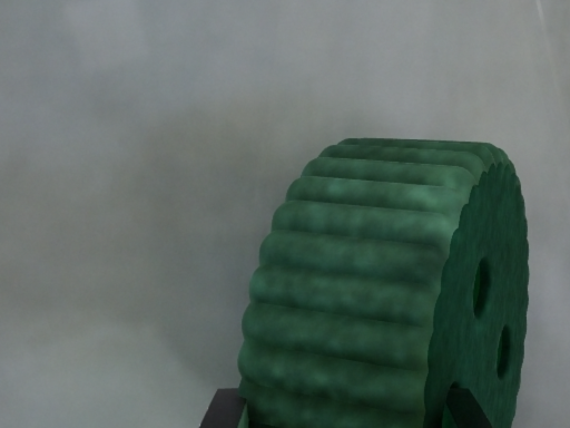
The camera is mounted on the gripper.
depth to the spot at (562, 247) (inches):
10.6
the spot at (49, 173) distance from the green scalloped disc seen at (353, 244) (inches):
4.0
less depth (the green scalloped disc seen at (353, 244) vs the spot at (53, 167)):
green scalloped disc seen at (353, 244)
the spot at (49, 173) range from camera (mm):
220
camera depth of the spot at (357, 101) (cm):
24.5
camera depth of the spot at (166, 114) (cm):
22.7
